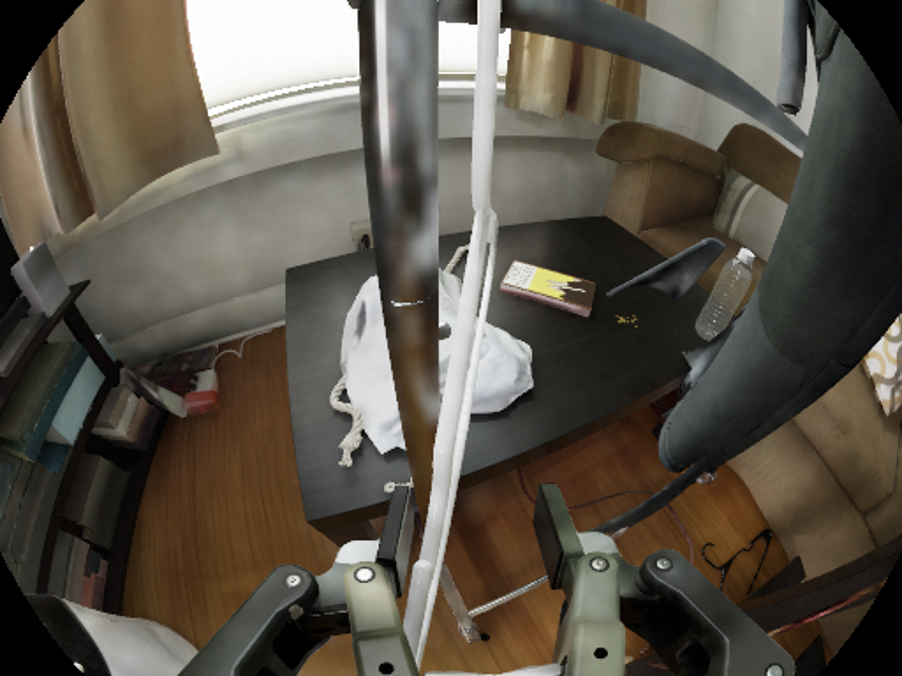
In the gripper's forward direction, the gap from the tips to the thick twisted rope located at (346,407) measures 288 millimetres.
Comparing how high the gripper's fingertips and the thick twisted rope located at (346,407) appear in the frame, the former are lower.
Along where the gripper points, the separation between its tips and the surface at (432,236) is 22 millimetres.
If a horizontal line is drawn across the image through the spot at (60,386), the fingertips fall below it.
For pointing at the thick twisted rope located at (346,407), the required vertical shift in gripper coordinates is down.
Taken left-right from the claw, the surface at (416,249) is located 21 millimetres left.
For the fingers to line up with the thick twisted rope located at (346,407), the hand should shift 144 millimetres left.
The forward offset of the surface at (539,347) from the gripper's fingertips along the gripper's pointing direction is 405 millimetres.
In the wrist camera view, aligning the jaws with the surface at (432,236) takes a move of 15 millimetres left and 96 millimetres up.
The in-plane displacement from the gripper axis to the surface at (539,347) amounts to 131 millimetres right and 51 millimetres down.
